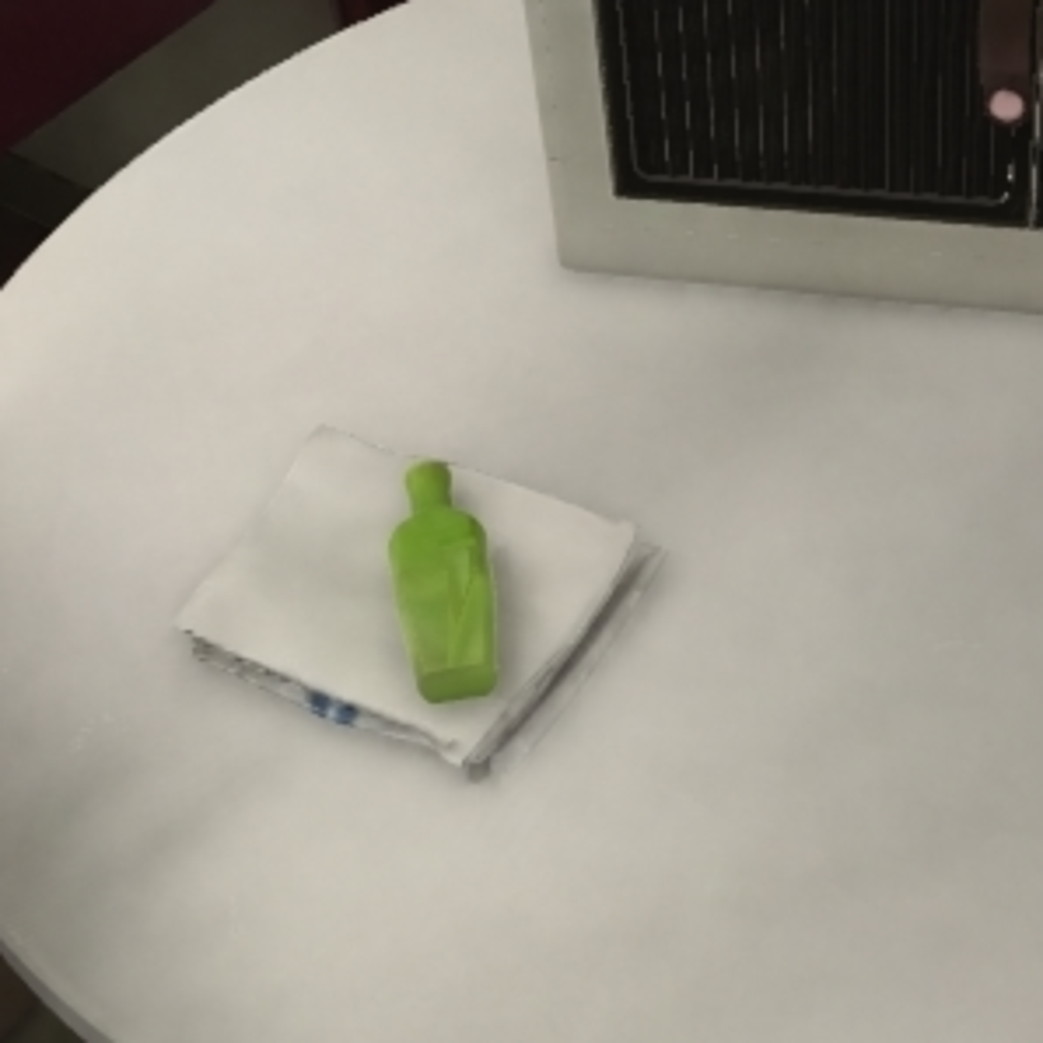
How wide do my fingers need to spread to hold the green bottle at pixel (x=453, y=663)?
A) 2.1 centimetres
B) 1.0 centimetres
C) 4.3 centimetres
C) 4.3 centimetres
